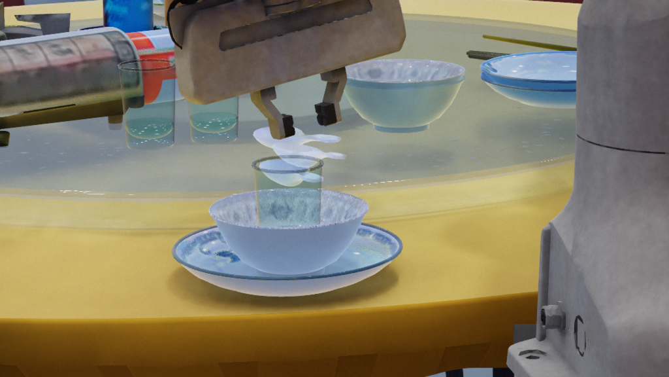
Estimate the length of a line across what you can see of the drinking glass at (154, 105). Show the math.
Physical size: about 4.5 cm
Opposite edges: (122, 105), (174, 105)
Size in the image = 174 - 122 = 52 px
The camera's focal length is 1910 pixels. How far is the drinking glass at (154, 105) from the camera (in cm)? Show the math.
Distance = focal length * physical size / size in the image = 1910 * 4.5 / 52 = 165.3 cm
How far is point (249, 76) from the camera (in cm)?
154.2
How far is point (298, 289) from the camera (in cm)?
130.1
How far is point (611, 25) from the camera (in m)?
1.06
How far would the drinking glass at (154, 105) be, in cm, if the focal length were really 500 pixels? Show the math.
Distance = focal length * physical size / size in the image = 500 * 4.5 / 52 = 43.3 cm
